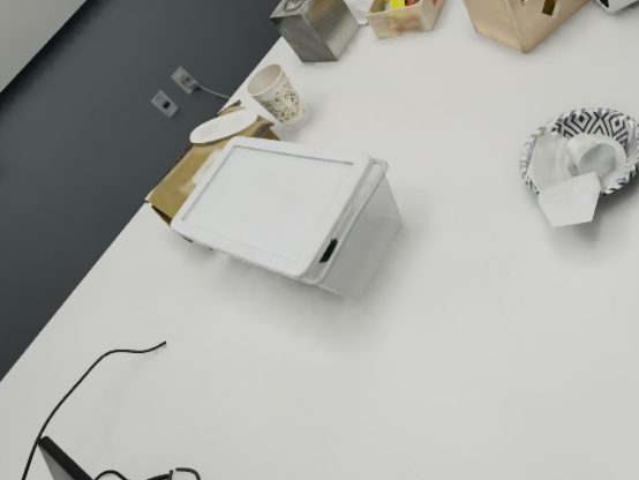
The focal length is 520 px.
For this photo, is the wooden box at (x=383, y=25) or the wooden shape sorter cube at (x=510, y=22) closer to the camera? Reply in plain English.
Closer: the wooden shape sorter cube
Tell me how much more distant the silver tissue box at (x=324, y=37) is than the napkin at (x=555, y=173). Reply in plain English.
Looks like 427 millimeters.
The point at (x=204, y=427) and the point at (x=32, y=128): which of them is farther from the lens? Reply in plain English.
The point at (x=32, y=128) is more distant.
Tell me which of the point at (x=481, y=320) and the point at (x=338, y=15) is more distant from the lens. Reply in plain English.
the point at (x=338, y=15)
